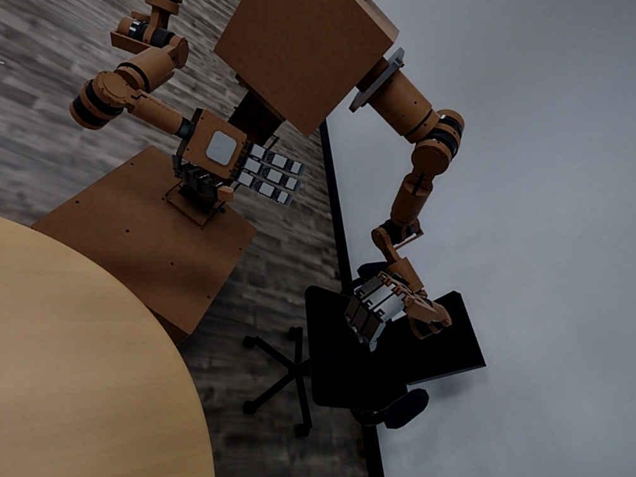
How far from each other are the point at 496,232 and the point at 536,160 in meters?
0.358

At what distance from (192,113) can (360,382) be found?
6.231 ft

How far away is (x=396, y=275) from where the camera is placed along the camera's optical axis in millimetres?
992

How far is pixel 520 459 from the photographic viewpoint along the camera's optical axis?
1.316m

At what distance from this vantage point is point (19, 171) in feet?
4.801

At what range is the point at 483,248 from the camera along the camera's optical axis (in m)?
1.701

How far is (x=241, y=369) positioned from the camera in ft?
5.357

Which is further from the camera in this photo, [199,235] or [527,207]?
[527,207]

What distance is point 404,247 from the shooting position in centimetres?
209.0

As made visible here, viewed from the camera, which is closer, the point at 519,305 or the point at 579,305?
the point at 579,305

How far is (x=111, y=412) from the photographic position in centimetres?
61.9

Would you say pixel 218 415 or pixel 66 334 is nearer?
pixel 66 334

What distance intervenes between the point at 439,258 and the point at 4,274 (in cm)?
170.1

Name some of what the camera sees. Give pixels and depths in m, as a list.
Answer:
- office chair (351,376): 1.374 m

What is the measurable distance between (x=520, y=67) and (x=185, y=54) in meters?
1.716

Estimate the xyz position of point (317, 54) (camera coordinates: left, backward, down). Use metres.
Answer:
(0.002, -0.804, -0.403)

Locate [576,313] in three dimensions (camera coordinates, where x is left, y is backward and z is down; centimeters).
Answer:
(-93.4, -132.9, 27.3)

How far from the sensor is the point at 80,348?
63.8 centimetres
